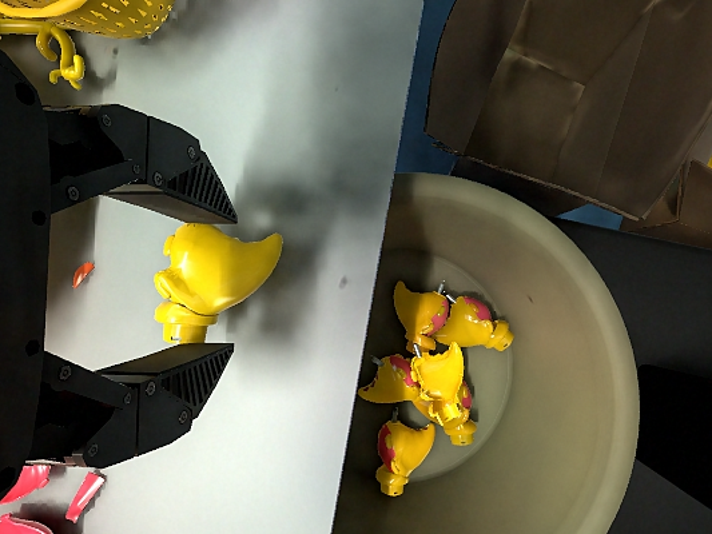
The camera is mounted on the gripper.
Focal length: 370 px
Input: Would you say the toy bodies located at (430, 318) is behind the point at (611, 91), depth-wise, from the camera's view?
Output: No.
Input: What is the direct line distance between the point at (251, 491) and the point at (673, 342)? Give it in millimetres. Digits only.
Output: 700
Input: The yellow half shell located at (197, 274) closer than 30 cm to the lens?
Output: Yes.
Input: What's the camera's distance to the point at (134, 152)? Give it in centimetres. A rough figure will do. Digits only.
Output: 12
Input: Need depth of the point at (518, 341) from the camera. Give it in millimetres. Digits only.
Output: 377
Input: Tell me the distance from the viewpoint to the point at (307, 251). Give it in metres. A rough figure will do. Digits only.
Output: 0.23
